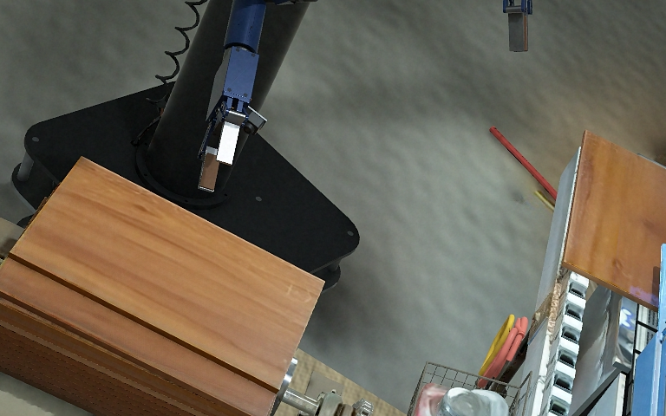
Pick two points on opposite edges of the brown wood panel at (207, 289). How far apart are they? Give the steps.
Actual span ~ 36.7 cm
Edge pixels: (44, 206), (301, 337)
Span in the image = sqrt((301 - 44)**2 + (337 - 206)**2) = 288 px
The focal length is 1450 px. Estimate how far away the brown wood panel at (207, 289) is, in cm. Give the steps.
Distance = focal length * actual span / span in the image = 1450 * 36.7 / 288 = 184.8 cm
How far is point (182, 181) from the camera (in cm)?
262.7
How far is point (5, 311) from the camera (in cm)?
171.4
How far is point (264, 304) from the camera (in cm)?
186.6
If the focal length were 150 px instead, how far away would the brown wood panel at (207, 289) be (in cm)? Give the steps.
Distance = focal length * actual span / span in the image = 150 * 36.7 / 288 = 19.1 cm
